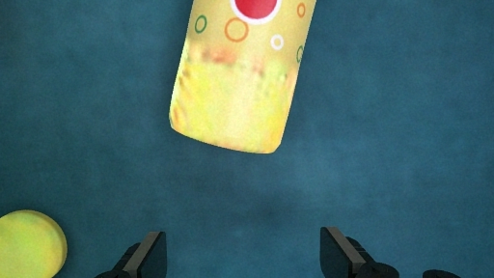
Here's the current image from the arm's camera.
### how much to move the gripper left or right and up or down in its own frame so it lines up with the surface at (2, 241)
149 mm to the left / 16 mm down.

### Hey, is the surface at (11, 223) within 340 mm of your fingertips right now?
Yep.

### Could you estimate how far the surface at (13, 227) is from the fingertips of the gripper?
~149 mm.

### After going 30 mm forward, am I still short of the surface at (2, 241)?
Yep.

